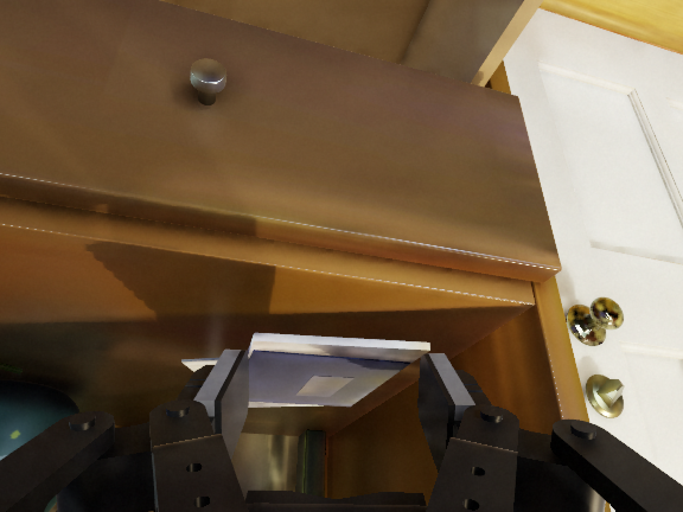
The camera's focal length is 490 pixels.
Input: What's the depth to the point at (50,459) in m?
Output: 0.090
Input: What's the depth to the point at (338,449) in m?
Output: 0.510
Input: What's the depth to the point at (215,360) in m?
Output: 0.167
Input: What's the depth to the point at (314,93) in m?
Output: 0.243
Input: What's the depth to the point at (18,36) in m?
Output: 0.207
